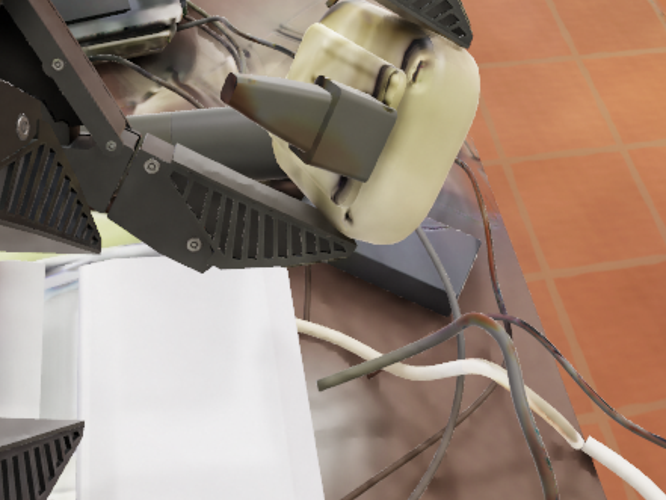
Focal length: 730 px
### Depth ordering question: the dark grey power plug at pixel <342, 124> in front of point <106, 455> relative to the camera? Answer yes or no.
Yes.

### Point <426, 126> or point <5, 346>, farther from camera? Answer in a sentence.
Of point <426, 126> and point <5, 346>, the one sitting further away is point <5, 346>.

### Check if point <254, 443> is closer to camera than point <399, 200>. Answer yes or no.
No.

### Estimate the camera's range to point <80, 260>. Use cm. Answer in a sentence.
From the lens, point <80, 260> is about 31.7 cm away.

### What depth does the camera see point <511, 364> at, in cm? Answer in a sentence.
Point <511, 364> has a depth from the camera of 32.5 cm.

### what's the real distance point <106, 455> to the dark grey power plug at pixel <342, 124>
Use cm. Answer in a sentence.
The distance separating point <106, 455> and the dark grey power plug at pixel <342, 124> is roughly 15.2 cm.

